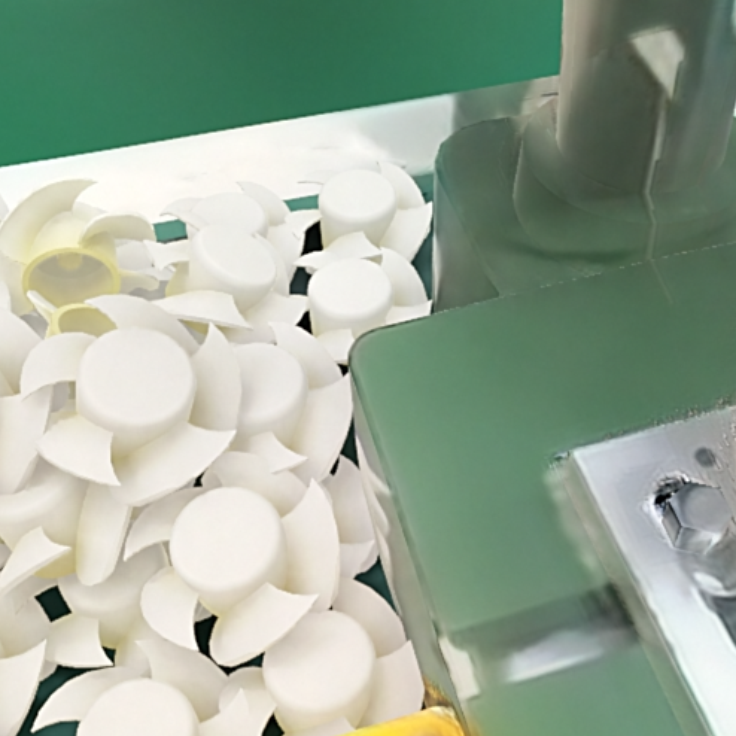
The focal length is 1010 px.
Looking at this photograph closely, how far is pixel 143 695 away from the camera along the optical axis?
211 millimetres

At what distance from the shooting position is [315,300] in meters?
0.286

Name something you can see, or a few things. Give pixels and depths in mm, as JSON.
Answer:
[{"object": "heaped impeller", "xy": [257, 556], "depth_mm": 210}]

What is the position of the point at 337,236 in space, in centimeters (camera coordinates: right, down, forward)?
(-0.9, -4.1, 31.6)

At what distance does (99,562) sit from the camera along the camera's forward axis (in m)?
0.219

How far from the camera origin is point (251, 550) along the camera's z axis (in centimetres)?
21.1

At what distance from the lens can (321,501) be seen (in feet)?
0.727

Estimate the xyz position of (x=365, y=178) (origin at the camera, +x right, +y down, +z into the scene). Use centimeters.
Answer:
(-0.1, -5.9, 32.0)

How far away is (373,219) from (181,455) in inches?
4.72

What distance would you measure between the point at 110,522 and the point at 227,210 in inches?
4.83

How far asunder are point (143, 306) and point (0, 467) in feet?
0.152

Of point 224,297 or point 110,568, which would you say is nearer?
point 110,568

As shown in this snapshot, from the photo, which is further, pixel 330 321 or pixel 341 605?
pixel 330 321

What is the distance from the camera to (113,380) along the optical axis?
213mm

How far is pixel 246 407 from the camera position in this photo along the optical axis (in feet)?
0.769

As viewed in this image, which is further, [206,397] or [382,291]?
[382,291]

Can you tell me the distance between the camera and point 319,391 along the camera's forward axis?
0.244 m

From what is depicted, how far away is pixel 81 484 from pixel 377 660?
2.97 inches
